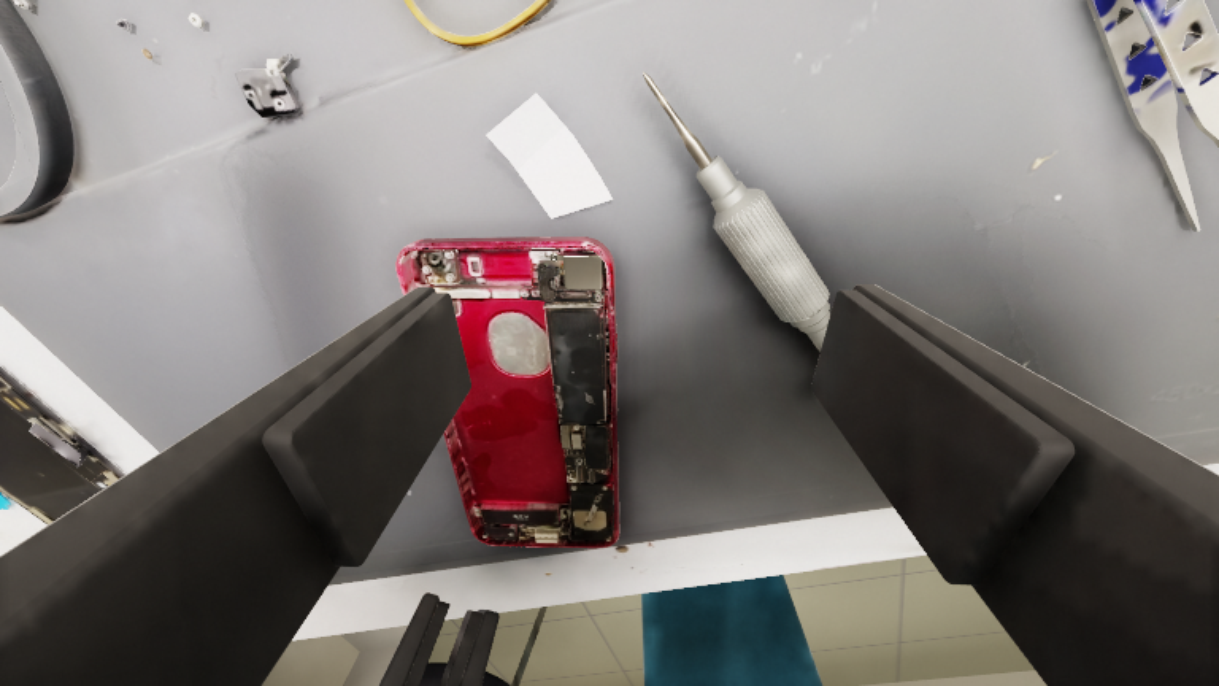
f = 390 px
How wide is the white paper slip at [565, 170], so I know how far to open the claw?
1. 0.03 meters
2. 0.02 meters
2. 0.02 meters
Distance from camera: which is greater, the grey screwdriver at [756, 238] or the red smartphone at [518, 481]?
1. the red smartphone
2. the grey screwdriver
1. the red smartphone
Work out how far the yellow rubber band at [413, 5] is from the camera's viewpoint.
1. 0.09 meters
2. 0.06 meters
1. 0.09 meters
